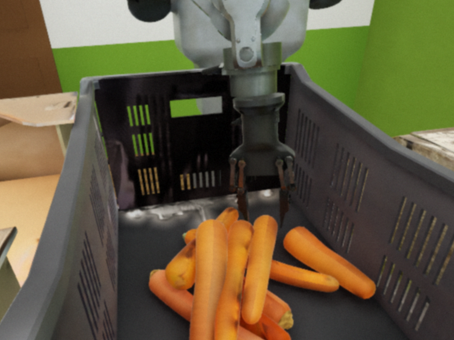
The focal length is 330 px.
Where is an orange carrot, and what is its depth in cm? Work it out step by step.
Pixel: (259, 270)
Endpoints: (247, 268), (270, 271)
Span in pixels = √((270 - 247)² + (271 - 268)²) = 23 px
Real span ≈ 2.8 cm
Distance from the camera = focal length × real span / span in pixels = 330 × 2.8 / 23 = 40.2 cm
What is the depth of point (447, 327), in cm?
33.1
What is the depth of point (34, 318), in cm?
14.7
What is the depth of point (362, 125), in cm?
41.4
